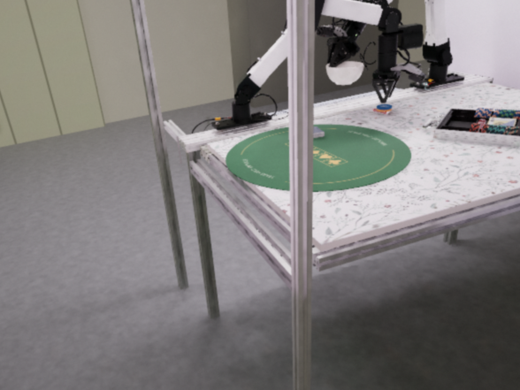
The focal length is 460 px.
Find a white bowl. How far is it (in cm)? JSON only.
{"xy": [352, 74], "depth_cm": 146.2}
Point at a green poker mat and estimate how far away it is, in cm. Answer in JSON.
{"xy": [344, 166], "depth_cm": 118.4}
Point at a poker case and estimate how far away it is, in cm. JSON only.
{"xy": [453, 128], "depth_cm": 129.6}
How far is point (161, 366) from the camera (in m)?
1.675
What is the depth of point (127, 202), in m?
2.933
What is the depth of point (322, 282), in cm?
200.1
